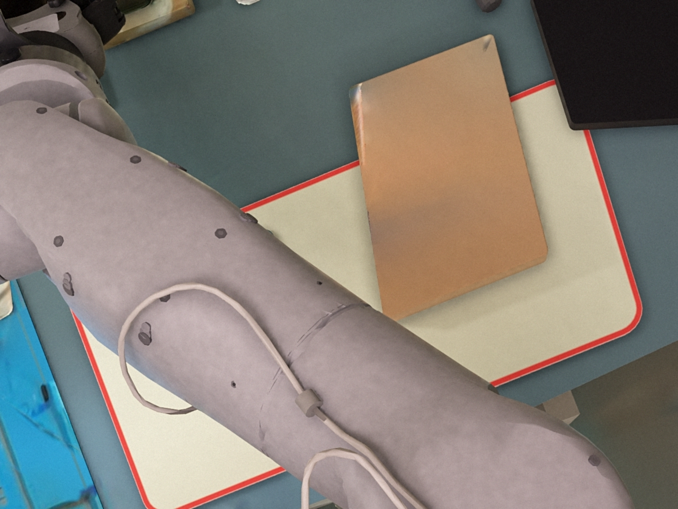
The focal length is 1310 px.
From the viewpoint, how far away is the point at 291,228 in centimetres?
105.2

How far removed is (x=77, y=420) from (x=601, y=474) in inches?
25.22

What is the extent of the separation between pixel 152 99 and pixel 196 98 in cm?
3.7

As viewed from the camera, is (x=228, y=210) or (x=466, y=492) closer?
(x=466, y=492)

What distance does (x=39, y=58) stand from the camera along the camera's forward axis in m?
0.721

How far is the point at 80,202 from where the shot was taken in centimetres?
60.3

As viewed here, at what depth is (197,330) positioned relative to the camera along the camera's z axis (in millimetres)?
569

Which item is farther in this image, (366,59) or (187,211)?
(366,59)

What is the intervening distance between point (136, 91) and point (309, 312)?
57.2 cm

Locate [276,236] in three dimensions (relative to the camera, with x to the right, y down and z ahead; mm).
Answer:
(-50, -15, 1052)

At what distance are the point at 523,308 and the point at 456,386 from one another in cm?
49.6

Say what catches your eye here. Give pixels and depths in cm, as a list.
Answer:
- tan rectangular slab (444, 209): 100.7 cm

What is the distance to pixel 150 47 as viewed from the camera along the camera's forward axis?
1.099m

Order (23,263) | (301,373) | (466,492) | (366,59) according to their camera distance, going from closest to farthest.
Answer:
(466,492) → (301,373) → (23,263) → (366,59)

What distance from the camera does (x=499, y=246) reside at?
0.997 meters

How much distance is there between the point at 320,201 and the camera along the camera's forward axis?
105.4 centimetres

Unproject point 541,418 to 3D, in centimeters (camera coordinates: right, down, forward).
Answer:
(7.8, 6.3, 50.6)

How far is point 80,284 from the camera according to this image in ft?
1.943
